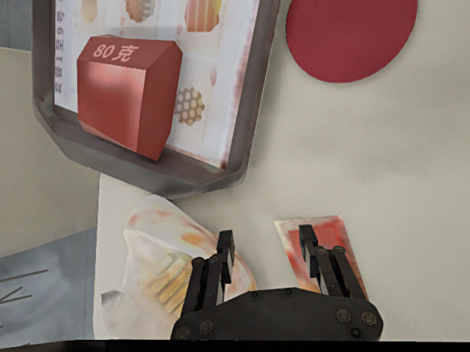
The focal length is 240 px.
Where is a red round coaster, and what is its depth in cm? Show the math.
Position in the image: (330, 21)
Edge pixels: (286, 23), (414, 23)
Size in the image = 414 - 286 = 128 px
True size ≈ 8.9 cm
Distance = focal length × true size / size in the image = 240 × 8.9 / 128 = 16.7 cm
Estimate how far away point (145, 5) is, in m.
0.239
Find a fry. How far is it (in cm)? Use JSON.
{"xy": [167, 273], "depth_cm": 23.3}
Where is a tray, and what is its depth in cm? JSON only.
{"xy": [82, 147], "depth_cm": 28.4}
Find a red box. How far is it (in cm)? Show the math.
Position in the image: (135, 79)
Edge pixels: (116, 143), (132, 39)
Size in the image = √((132 - 116)² + (143 - 39)²) = 105 px
True size ≈ 10.0 cm
Distance = focal length × true size / size in the image = 240 × 10.0 / 105 = 22.9 cm
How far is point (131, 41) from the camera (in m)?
0.230
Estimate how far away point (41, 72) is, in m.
0.301
